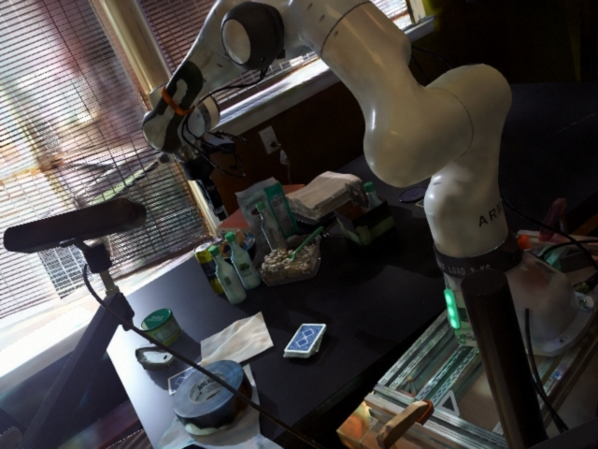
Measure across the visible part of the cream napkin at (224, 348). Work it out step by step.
Real size ≈ 16.5 cm
Edge pixels: (201, 360), (266, 327)
Apparent size = √((266 − 201)² + (360 − 327)²) = 73 px
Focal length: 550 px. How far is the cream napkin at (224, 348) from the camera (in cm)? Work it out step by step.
Depth = focal length × real size ÷ apparent size = 550 × 16.5 ÷ 73 = 124.3 cm
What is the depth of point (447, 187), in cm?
79.9
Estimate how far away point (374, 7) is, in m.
0.784
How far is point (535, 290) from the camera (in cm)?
78.6
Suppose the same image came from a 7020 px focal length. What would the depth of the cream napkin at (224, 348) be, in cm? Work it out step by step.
Depth = focal length × real size ÷ apparent size = 7020 × 16.5 ÷ 73 = 1586.7 cm
